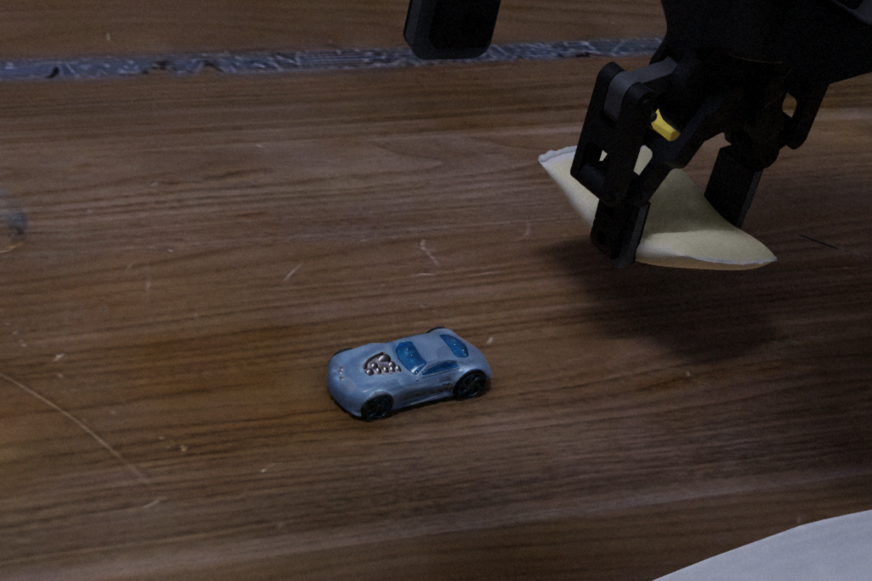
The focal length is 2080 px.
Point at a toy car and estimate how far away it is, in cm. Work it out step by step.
Pixel: (383, 390)
Edge pixels: (400, 338), (415, 404)
Apparent size = √((415 - 400)² + (404 - 338)²) = 68 px
True size ≈ 3.0 cm
Distance = focal length × true size / apparent size = 2080 × 3.0 / 68 = 91.8 cm
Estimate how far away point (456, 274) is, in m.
0.991
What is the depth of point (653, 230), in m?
0.940
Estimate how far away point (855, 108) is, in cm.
121.9
